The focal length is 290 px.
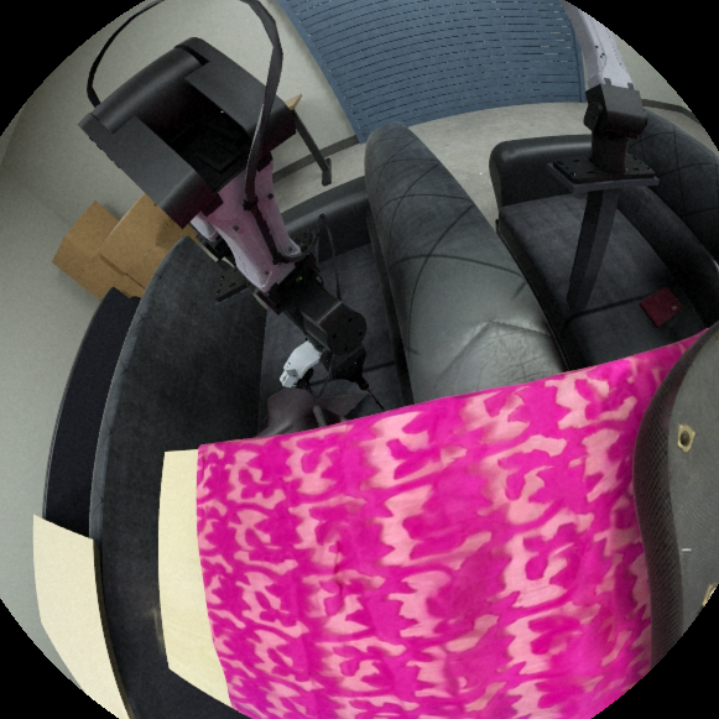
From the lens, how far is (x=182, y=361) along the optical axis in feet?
2.610

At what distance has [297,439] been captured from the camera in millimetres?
290

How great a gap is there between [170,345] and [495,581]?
933 mm

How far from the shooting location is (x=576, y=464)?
17.6cm

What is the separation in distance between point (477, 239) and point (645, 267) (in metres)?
0.739

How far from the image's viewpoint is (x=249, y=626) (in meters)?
0.207

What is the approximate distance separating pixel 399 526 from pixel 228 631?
0.258m

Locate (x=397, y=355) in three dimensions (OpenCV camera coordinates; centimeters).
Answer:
(7.8, -0.8, 58.7)

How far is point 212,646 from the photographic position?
0.665 feet

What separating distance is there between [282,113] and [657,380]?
0.360 meters

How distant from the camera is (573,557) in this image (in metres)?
0.140

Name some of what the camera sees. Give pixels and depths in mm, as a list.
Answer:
- maroon notebook (655,309): 481 mm

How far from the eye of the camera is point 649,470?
0.111 meters

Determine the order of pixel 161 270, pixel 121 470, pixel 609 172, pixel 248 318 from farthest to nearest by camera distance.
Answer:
pixel 248 318 → pixel 161 270 → pixel 121 470 → pixel 609 172

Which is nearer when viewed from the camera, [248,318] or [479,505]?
[479,505]

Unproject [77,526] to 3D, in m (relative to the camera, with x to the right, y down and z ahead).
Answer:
(-1.377, 0.803, 0.764)

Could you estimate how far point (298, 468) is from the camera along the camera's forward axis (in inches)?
10.76

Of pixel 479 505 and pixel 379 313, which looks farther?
pixel 379 313
